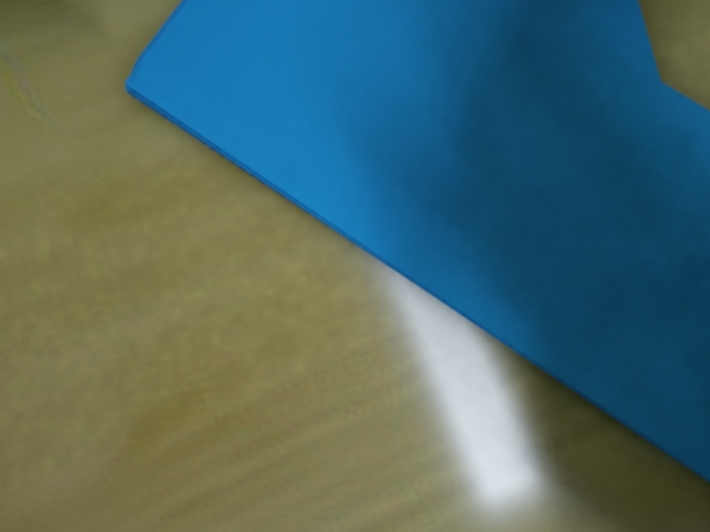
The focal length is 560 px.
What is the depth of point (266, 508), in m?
0.143
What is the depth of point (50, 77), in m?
0.163
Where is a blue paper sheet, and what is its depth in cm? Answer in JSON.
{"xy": [449, 86], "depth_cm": 15.5}
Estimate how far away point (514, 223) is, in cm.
14.9
